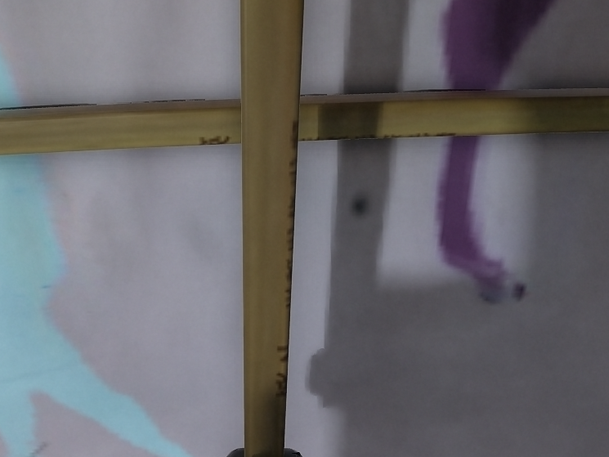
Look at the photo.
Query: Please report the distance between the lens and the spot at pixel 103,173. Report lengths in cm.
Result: Around 9.1 cm.
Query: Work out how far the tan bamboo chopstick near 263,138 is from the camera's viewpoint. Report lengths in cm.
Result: The tan bamboo chopstick near 263,138 sits about 5.7 cm away.
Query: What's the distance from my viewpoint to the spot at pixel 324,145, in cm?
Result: It's 9.1 cm away.
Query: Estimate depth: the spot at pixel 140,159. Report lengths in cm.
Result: Around 9.0 cm.
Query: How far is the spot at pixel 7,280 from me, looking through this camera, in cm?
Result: Around 10.0 cm.
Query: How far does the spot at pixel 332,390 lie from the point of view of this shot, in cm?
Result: It's about 12.3 cm away.
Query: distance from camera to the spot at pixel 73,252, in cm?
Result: About 10.1 cm from the camera.
